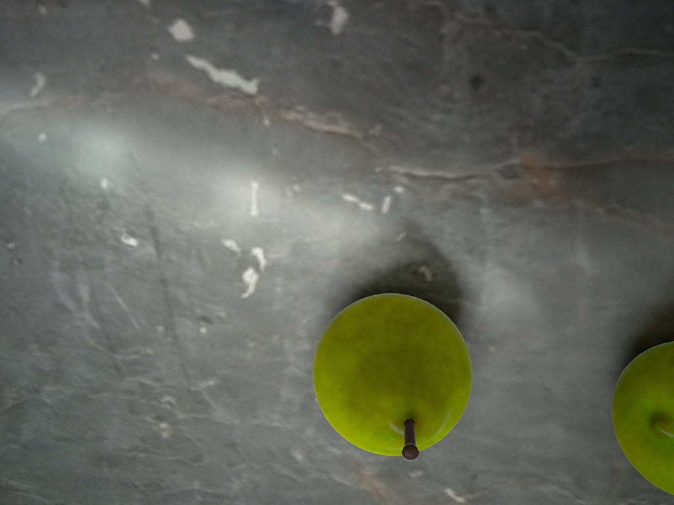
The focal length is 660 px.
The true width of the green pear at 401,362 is 31 mm.
